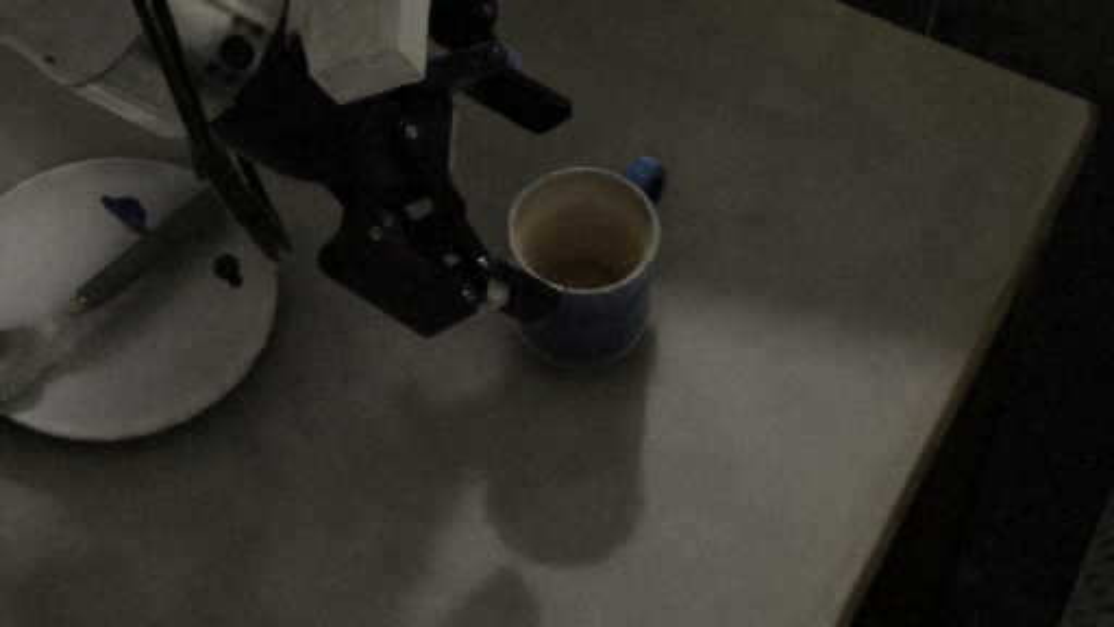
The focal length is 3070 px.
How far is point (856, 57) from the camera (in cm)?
137.8
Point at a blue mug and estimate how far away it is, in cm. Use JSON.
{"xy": [595, 327], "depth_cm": 125.4}
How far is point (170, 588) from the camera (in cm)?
123.3
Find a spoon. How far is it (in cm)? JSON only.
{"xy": [205, 205], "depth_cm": 130.0}
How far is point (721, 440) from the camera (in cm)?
127.2
